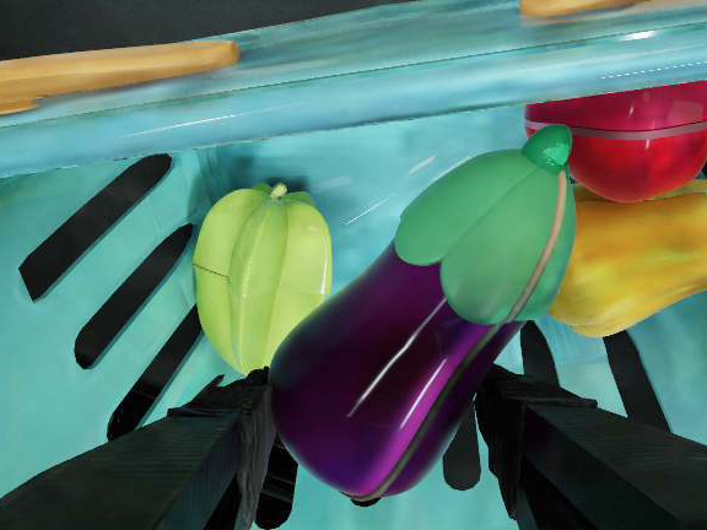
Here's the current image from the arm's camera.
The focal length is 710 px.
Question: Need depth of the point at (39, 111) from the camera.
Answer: 11.9 cm

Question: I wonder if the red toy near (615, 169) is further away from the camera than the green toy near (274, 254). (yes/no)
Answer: No

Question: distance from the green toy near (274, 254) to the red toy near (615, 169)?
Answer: 11.0 cm

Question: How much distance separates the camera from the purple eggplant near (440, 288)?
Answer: 11.7 cm

